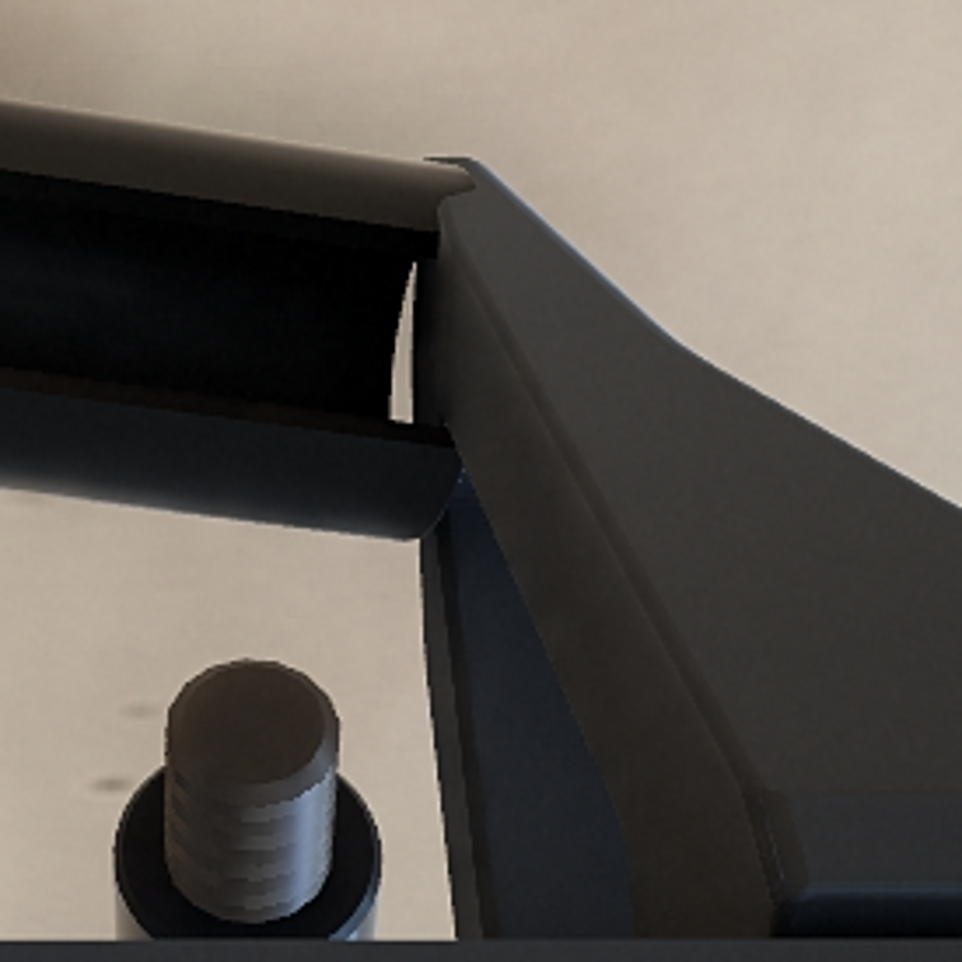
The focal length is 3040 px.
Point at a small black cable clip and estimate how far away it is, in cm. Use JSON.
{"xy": [190, 295], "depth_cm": 15.7}
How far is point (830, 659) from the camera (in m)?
0.092
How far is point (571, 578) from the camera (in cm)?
11.0
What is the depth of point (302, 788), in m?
0.158
